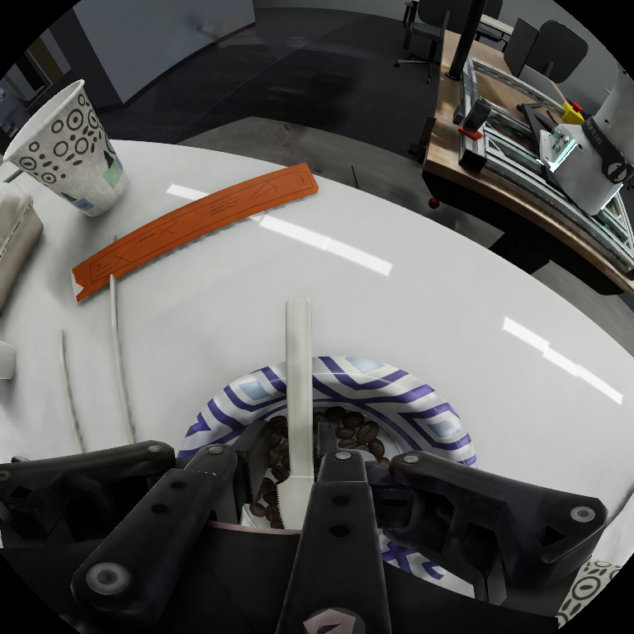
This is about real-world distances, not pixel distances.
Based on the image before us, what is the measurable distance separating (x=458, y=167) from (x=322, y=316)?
38.3 cm

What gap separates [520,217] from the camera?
37.4 cm

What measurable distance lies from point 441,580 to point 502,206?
1.713 ft

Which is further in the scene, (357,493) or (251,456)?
(251,456)

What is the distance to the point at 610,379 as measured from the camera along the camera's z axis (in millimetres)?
144

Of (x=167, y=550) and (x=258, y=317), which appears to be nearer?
(x=167, y=550)

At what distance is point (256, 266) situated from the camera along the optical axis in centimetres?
17.2

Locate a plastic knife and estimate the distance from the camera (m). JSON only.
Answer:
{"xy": [295, 376], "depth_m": 0.111}

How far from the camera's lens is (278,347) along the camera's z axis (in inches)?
6.22

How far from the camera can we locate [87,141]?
0.13 m

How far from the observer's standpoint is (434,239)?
0.580ft

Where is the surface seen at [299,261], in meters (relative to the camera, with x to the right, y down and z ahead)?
(-0.011, -0.036, 0.172)

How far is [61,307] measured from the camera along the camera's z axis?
0.546 feet

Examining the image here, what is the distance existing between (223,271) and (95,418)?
148mm

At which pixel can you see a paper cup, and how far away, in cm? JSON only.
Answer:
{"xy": [81, 161], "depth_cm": 13.1}

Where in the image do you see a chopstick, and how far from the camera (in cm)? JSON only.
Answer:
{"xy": [76, 440], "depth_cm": 13.2}

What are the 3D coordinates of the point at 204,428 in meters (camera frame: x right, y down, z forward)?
(-0.050, 0.050, 0.108)

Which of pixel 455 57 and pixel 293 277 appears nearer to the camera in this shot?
pixel 293 277

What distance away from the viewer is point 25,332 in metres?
0.16

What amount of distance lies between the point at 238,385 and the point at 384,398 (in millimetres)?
65
